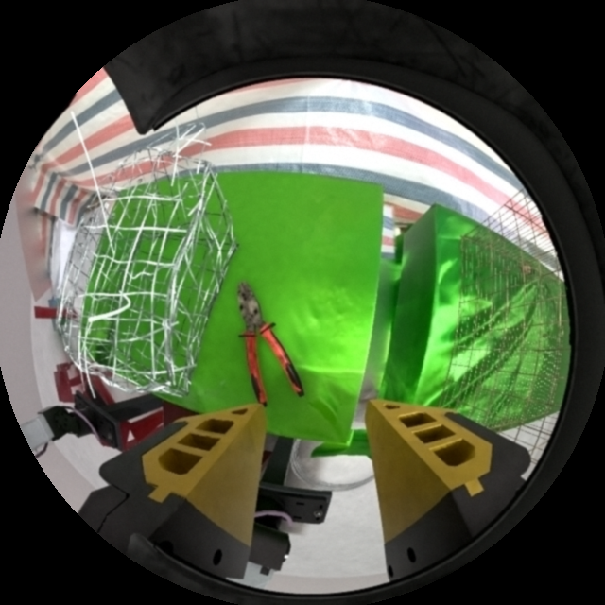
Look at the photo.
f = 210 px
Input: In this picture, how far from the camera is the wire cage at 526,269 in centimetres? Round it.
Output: 24
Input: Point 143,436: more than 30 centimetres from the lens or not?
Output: Yes.
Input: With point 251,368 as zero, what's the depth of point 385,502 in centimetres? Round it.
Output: -22
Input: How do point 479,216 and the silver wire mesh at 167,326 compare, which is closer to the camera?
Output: silver wire mesh at 167,326
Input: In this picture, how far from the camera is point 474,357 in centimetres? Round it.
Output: 26
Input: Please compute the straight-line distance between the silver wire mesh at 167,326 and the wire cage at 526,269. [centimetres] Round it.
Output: 53
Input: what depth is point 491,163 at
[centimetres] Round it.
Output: 40
